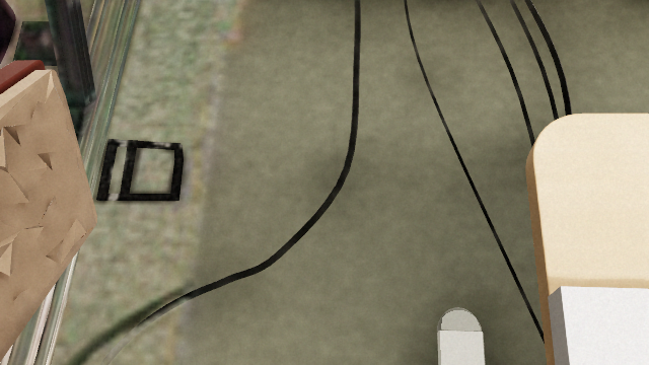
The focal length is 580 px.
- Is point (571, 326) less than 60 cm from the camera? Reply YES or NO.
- YES
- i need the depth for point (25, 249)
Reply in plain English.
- The depth of point (25, 249) is 6.3 cm.
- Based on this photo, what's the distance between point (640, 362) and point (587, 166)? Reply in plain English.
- The Euclidean distance from point (640, 362) to point (587, 166) measures 9.9 cm.
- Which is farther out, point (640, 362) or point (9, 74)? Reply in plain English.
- Between point (640, 362) and point (9, 74), the one lying at greater depth is point (640, 362).
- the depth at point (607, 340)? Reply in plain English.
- The camera is separated from point (607, 340) by 23.7 cm.
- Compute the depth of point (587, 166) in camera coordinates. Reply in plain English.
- The depth of point (587, 166) is 29.0 cm.
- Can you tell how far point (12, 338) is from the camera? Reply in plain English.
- Point (12, 338) has a depth from the camera of 6.1 cm.
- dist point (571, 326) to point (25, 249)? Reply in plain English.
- The distance separating point (571, 326) and point (25, 249) is roughly 22.8 cm.
